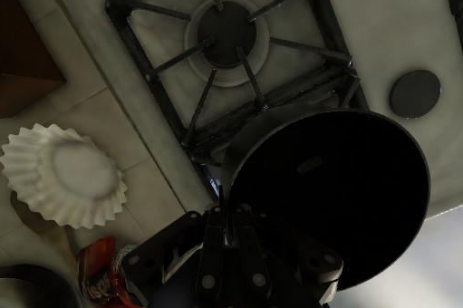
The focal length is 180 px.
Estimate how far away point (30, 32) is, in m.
0.23
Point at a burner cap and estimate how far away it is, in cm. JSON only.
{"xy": [419, 100], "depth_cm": 25.5}
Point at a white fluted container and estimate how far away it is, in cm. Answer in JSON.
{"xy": [91, 181], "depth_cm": 27.8}
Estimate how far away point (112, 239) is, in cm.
27.4
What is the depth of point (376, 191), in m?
0.21
